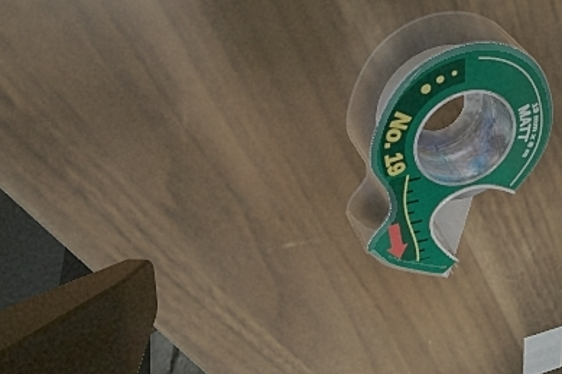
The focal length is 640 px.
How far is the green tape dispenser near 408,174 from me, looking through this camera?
about 7.2 in
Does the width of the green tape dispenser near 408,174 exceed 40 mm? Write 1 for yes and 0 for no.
1
